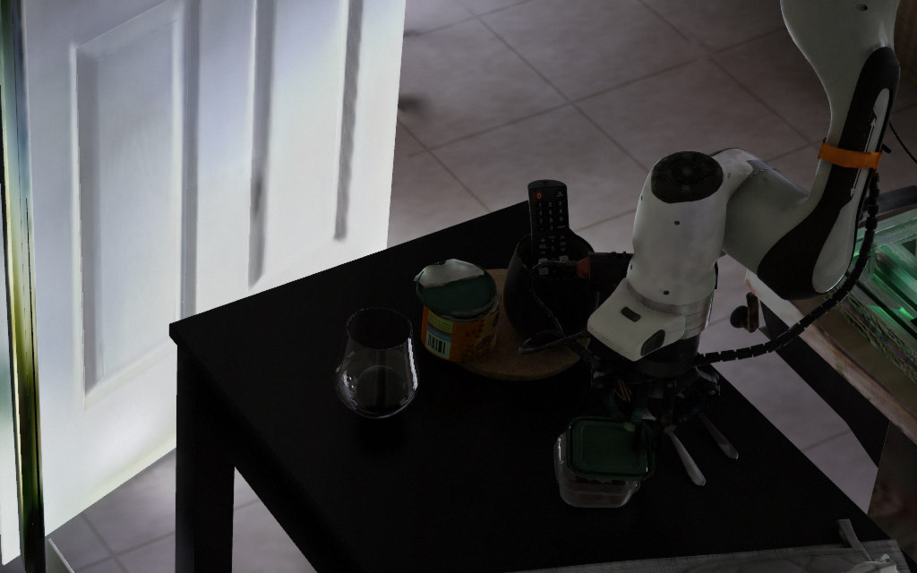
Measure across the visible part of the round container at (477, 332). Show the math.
True size: about 8.9 cm
Opposite edges: (421, 340), (497, 319)
Size in the image = sqrt((497 - 421)^2 + (340 - 319)^2) = 79 px
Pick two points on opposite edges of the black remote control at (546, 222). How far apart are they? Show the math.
True size: about 4.3 cm
Opposite edges: (531, 223), (568, 221)
Size in the image = sqrt((568 - 531)^2 + (223 - 221)^2) = 37 px
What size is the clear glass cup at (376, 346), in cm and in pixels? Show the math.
True size: about 11.8 cm
Opposite edges: (376, 307), (376, 418)
Size in the image = 418 - 307 = 111 px
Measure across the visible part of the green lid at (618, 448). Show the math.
True size: about 9.2 cm
Opposite edges: (566, 445), (653, 451)
Size in the image = sqrt((653 - 566)^2 + (451 - 445)^2) = 87 px
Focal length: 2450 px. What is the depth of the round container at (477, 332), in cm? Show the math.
Depth = focal length * true size / size in the image = 2450 * 8.9 / 79 = 276.0 cm
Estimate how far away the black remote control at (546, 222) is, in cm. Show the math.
Depth = focal length * true size / size in the image = 2450 * 4.3 / 37 = 284.7 cm
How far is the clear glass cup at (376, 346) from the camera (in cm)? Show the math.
Depth = focal length * true size / size in the image = 2450 * 11.8 / 111 = 260.5 cm
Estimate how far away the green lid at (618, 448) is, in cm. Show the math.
Depth = focal length * true size / size in the image = 2450 * 9.2 / 87 = 259.1 cm
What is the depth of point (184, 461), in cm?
282.1
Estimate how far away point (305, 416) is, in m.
2.621
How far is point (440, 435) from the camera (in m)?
2.614
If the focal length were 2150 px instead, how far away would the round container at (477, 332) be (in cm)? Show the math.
Depth = focal length * true size / size in the image = 2150 * 8.9 / 79 = 242.2 cm
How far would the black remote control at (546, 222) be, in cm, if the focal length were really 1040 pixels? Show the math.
Depth = focal length * true size / size in the image = 1040 * 4.3 / 37 = 120.9 cm
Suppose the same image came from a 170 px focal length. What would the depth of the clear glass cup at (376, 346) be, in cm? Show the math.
Depth = focal length * true size / size in the image = 170 * 11.8 / 111 = 18.1 cm
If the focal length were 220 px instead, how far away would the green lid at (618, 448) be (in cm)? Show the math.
Depth = focal length * true size / size in the image = 220 * 9.2 / 87 = 23.3 cm
